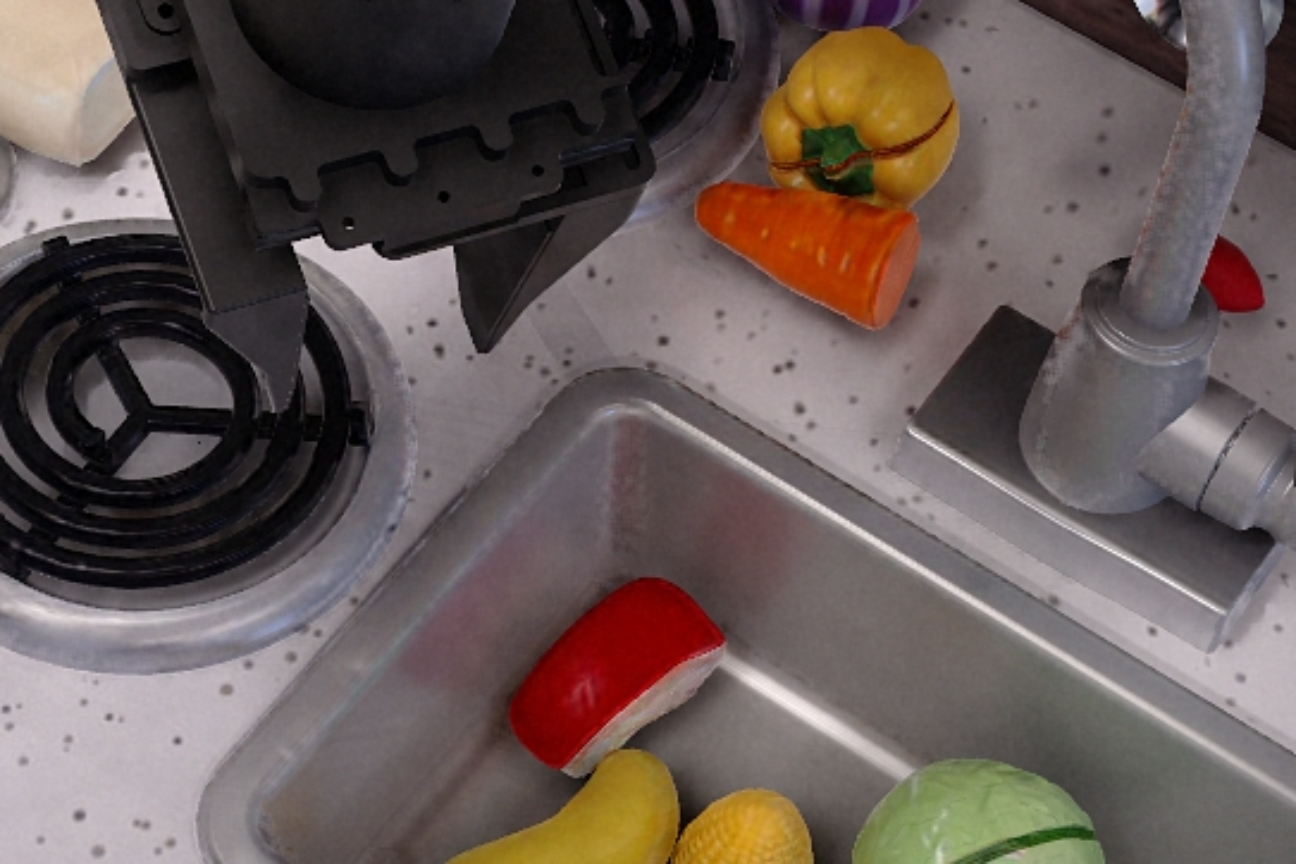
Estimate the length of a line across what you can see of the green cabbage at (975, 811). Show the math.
Actual size ≈ 5.2 cm
Opposite edges: (871, 811), (1085, 811)
Size in pixels = 1085 - 871 = 214 px
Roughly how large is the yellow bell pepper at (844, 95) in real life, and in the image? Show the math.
Actual size ≈ 5.0 cm
Opposite edges: (759, 121), (943, 66)
Size in pixels = sqrt((943 - 759)^2 + (121 - 66)^2) = 192 px
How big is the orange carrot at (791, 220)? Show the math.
Actual size ≈ 5.7 cm
Opposite edges: (716, 183), (909, 280)
Size in pixels = sqrt((909 - 716)^2 + (280 - 183)^2) = 216 px
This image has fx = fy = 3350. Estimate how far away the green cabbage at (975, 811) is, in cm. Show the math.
Distance from the camera = focal length * actual size / size in pixels = 3350 * 5.2 / 214 = 81.4 cm
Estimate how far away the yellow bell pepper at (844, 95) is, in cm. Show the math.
Distance from the camera = focal length * actual size / size in pixels = 3350 * 5.0 / 192 = 87.2 cm
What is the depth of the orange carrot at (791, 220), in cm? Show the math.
Distance from the camera = focal length * actual size / size in pixels = 3350 * 5.7 / 216 = 88.4 cm
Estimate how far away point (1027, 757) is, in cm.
85.1
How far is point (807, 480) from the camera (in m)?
0.846
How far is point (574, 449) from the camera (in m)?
0.850
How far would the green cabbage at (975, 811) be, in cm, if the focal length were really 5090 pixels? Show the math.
Distance from the camera = focal length * actual size / size in pixels = 5090 * 5.2 / 214 = 123.7 cm
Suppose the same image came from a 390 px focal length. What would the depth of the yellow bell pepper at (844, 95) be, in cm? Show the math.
Distance from the camera = focal length * actual size / size in pixels = 390 * 5.0 / 192 = 10.2 cm
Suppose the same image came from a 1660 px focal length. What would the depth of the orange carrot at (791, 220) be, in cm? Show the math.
Distance from the camera = focal length * actual size / size in pixels = 1660 * 5.7 / 216 = 43.8 cm
